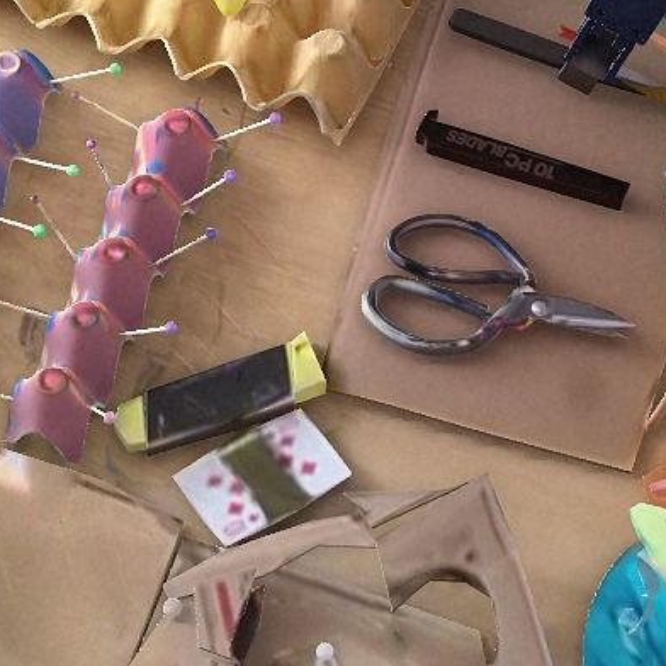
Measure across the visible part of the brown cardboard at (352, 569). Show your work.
True size: about 20.2 cm
Endpoints: (171, 569), (522, 569)
Size in pixels = 522 - 171 = 351 px
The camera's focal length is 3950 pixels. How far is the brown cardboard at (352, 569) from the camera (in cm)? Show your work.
Distance = focal length * true size / size in pixels = 3950 * 20.2 / 351 = 227.3 cm
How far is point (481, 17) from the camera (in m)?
2.412
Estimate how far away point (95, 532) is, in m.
2.222
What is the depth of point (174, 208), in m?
2.322
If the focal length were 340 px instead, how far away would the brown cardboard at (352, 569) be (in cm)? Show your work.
Distance = focal length * true size / size in pixels = 340 * 20.2 / 351 = 19.6 cm
